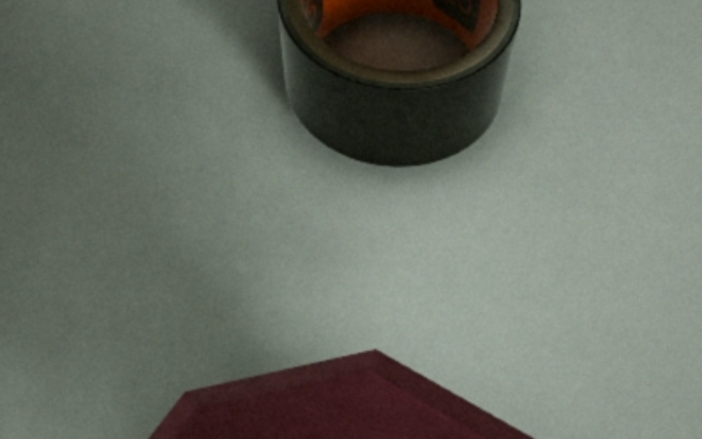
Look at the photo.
Say the depth of the spot at pixel <348, 161>.
Answer:
18.5 centimeters
Say the depth of the spot at pixel <440, 341>.
Answer:
16.5 centimeters
In this picture, how far from the camera is the spot at pixel <364, 184>?
Answer:
18.2 centimeters
